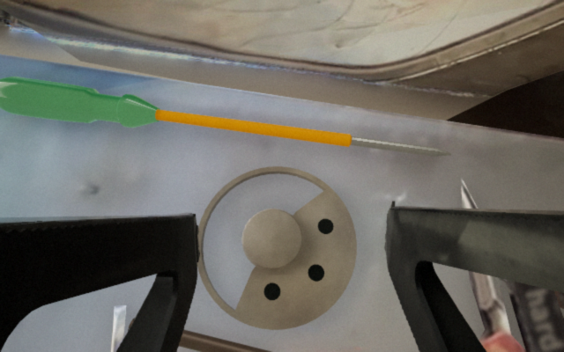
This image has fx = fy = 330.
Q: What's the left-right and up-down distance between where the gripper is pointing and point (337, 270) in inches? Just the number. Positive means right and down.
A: 1.1, 2.3
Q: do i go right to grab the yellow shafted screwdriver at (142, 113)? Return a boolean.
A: false
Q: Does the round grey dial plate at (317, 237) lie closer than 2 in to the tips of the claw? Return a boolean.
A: false
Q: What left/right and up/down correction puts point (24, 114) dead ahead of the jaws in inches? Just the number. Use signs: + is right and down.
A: -6.4, -0.7
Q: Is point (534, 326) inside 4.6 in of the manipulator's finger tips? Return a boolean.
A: false
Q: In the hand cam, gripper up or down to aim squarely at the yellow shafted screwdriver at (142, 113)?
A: up
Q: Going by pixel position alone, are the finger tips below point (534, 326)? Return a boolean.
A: false
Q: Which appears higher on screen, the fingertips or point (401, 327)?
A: the fingertips
